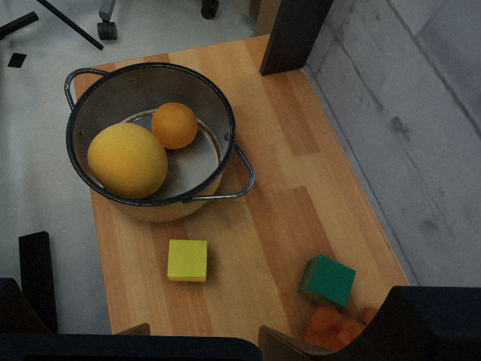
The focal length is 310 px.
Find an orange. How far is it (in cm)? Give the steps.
Position in the image: (175, 134)
Opposite edges: (151, 125), (197, 125)
Span in the image = 197 - 151 = 46 px
Real span ≈ 4.1 cm
Depth = focal length × real span / span in the image = 310 × 4.1 / 46 = 27.6 cm
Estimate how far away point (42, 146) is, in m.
0.940
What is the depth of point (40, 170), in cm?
91.0
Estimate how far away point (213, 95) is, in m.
0.257
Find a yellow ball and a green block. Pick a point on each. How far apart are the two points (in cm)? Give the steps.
Yellow ball: at (118, 164), depth ≈ 22.6 cm
Green block: at (320, 277), depth ≈ 23.1 cm
Offset in the image plane ≈ 17.3 cm
Depth offset = 23.1 - 22.6 = 0.5 cm
Total distance = √(offset in the image plane² + depth offset²) = √(17.3² + 0.5²) = 17.3 cm
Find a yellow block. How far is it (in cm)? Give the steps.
Position in the image: (182, 255)
Opposite edges: (186, 280), (187, 240)
Span in the image = √((187 - 186)² + (280 - 240)²) = 40 px
Real span ≈ 3.3 cm
Depth = focal length × real span / span in the image = 310 × 3.3 / 40 = 25.6 cm
